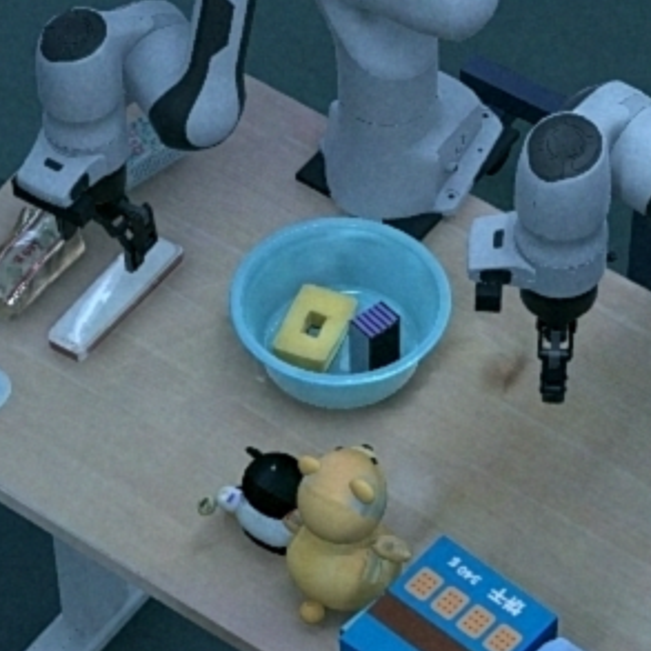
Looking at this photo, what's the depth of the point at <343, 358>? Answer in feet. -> 12.1 feet.
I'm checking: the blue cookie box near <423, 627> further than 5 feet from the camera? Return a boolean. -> True
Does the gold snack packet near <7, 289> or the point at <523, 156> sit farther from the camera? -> The gold snack packet near <7, 289>.
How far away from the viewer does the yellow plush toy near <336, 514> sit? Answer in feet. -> 10.9 feet.
